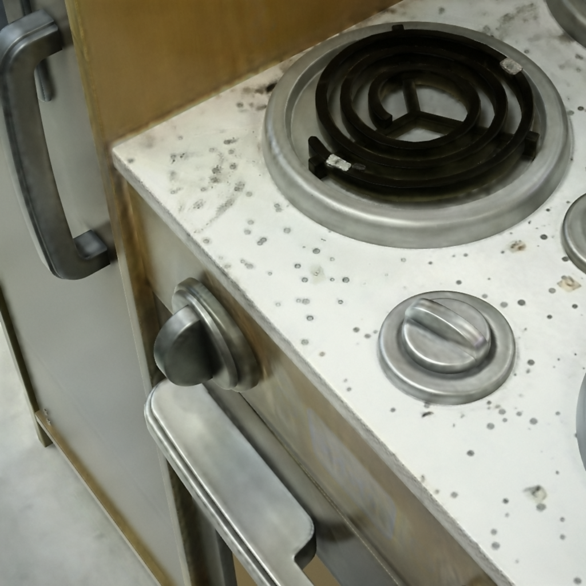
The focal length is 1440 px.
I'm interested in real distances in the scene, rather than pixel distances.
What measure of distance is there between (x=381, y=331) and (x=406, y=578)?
112 mm

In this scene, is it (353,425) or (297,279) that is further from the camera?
(297,279)

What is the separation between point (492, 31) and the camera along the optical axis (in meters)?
0.680

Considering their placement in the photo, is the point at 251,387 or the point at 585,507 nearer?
the point at 585,507

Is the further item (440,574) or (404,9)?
(404,9)

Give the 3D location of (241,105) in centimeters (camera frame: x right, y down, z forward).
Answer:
(-2.4, -8.6, 65.5)

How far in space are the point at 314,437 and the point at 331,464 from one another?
14 mm

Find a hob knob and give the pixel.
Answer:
[456,332]

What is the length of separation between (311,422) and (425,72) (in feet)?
0.540

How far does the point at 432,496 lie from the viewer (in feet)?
1.703

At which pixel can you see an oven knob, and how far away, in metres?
(179, 357), 0.625 metres

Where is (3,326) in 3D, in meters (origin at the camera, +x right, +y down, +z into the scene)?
(-0.223, 0.026, 1.104)

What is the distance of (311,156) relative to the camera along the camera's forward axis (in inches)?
24.24

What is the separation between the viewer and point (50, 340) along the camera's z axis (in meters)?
1.001

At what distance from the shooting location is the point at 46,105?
0.716 metres

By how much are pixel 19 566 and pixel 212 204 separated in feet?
2.042

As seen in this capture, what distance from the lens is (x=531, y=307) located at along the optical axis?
1.877 feet

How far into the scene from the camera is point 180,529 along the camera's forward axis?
35.13 inches

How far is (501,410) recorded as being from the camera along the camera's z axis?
1.775ft
